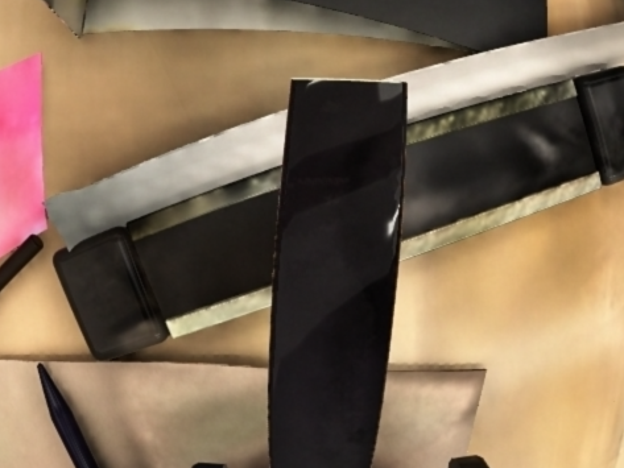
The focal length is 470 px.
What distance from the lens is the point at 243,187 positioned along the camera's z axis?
5.44 inches

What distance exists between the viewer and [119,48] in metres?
0.145

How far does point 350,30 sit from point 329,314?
108mm

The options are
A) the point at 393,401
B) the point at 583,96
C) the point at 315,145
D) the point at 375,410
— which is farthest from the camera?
the point at 393,401

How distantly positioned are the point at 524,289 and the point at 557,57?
8.4 centimetres

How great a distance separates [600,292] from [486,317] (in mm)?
53

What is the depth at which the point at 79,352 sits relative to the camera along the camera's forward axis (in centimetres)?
15.6

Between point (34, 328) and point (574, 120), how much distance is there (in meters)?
0.208

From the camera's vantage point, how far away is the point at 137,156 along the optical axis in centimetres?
15.0

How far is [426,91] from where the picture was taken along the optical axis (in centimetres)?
13.7

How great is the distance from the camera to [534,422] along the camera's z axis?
17.1 cm

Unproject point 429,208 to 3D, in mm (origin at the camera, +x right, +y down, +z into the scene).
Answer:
(36, -8, 144)

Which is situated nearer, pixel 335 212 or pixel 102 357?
pixel 335 212

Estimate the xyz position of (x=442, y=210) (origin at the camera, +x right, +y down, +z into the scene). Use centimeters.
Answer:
(4.1, -0.8, 14.4)

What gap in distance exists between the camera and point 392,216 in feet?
0.233

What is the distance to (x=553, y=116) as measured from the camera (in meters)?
0.143

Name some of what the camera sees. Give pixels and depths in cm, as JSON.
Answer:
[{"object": "dark pen", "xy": [77, 451], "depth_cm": 14.9}, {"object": "black utensil", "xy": [342, 124], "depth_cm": 6.4}, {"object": "long black bar", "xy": [494, 154], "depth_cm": 14.3}]

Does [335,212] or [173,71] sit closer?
[335,212]
